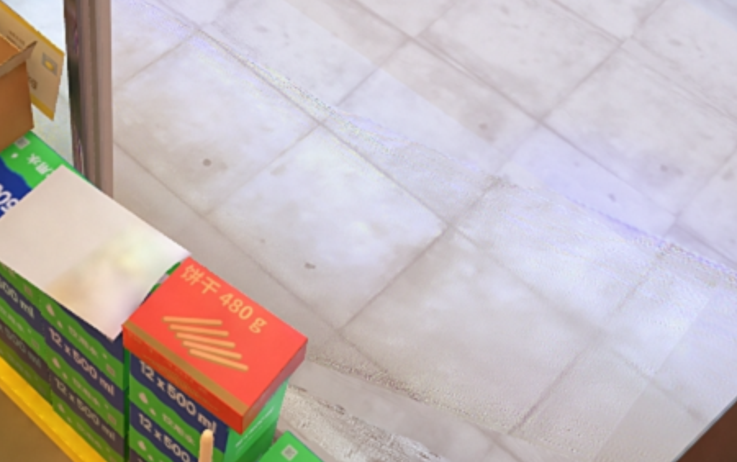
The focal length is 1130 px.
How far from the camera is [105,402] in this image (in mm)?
2752

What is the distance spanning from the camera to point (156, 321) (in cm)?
232.3

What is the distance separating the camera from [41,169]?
8.503ft

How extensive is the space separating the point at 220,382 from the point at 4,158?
79.2 cm

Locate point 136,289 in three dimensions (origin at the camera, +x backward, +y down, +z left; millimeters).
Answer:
(-2454, 128, 508)

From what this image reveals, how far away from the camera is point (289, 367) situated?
92.86 inches

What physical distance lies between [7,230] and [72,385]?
1.792 ft

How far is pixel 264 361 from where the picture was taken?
232.0cm

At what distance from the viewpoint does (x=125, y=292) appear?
96.28 inches

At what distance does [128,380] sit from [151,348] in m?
0.342

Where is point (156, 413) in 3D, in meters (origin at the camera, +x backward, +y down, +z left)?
(-2.543, 0.414, 0.481)

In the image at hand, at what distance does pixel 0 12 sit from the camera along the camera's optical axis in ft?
8.175

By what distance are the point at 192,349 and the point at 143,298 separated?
213mm

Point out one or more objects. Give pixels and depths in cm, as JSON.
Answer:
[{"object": "red carton", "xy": [205, 349], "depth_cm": 231.0}]

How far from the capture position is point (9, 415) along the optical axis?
318.3 centimetres
